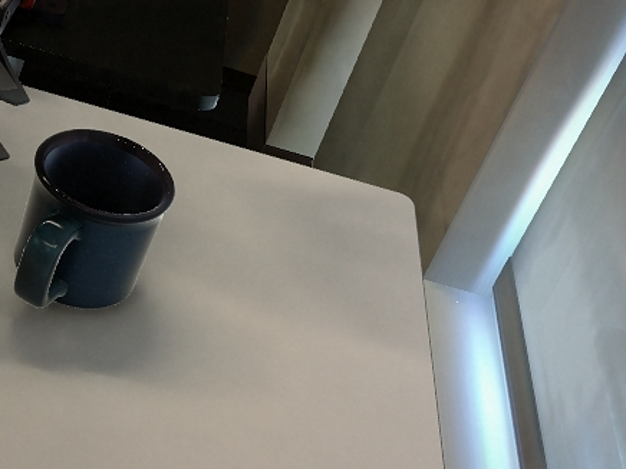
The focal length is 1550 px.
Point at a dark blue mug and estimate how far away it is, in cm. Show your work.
Location: (101, 187)
Endpoints: (75, 308), (114, 133)
Size in pixels = √((114 − 75)² + (308 − 133)²) = 179 px
Actual size ≈ 13.4 cm
Distance from the camera = focal length × actual size / size in pixels = 1550 × 13.4 / 179 = 116.0 cm
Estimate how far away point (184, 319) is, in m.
1.174
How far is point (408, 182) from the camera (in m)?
2.113
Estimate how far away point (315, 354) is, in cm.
119.5
